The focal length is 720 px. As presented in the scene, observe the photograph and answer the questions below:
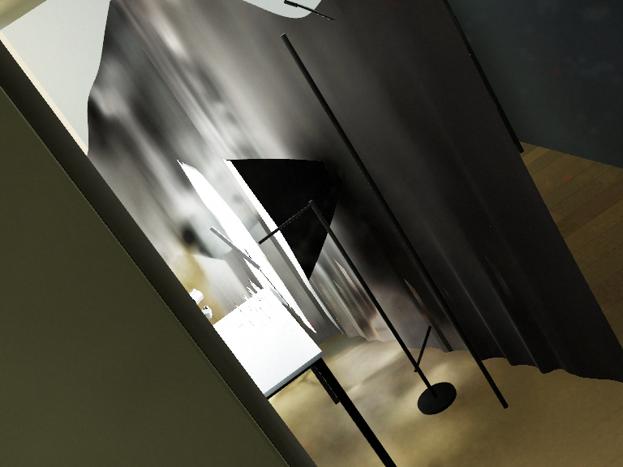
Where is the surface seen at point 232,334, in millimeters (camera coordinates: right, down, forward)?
(-375, 479, 3404)

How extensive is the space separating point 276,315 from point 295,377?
1.752 ft

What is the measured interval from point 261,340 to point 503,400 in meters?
1.09

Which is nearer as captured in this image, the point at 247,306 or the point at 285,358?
the point at 285,358

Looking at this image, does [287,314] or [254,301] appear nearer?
[287,314]

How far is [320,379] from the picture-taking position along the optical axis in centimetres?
384.6

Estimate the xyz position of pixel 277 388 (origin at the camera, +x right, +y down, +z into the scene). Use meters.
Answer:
(-0.136, 0.611, 2.826)

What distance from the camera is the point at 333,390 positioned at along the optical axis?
116.54 inches

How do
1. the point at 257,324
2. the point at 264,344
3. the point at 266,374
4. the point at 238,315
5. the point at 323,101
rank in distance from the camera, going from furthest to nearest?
the point at 238,315
the point at 257,324
the point at 264,344
the point at 266,374
the point at 323,101

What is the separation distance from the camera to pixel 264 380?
2901 mm

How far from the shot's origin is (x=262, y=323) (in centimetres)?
338.8

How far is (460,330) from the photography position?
300.0 cm

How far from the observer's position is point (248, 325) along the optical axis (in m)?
3.47

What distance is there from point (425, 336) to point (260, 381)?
1.12m

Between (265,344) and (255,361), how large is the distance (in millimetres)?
114

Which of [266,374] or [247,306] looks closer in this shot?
[266,374]

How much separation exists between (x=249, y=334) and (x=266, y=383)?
531mm

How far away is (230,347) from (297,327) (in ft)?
1.16

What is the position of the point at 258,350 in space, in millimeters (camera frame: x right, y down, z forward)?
(-235, 518, 3172)

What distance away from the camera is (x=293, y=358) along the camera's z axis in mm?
2926

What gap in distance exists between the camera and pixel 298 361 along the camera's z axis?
2.88 metres

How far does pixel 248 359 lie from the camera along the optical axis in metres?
3.15

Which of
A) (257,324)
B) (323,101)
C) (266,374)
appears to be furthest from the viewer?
(257,324)
